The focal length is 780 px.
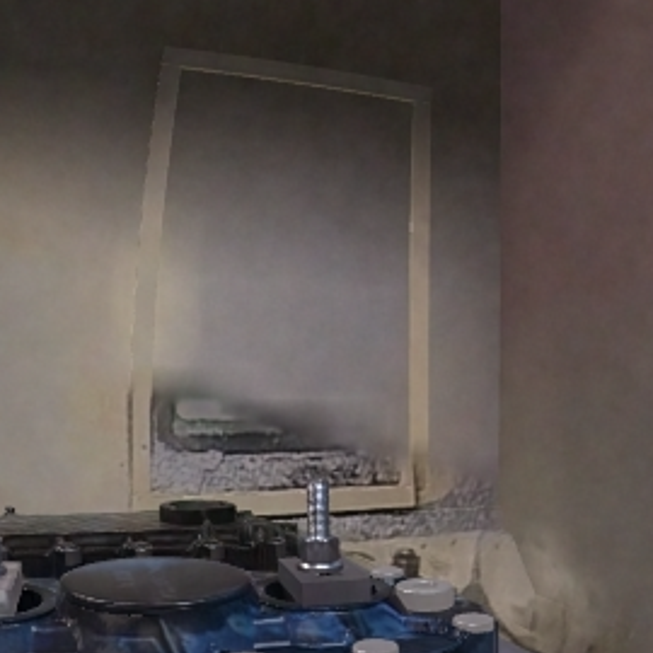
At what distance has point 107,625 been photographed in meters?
0.39

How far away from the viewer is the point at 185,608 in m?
0.40

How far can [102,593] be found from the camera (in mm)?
410

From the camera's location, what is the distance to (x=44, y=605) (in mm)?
417

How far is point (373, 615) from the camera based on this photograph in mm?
438

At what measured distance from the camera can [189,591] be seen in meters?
0.42
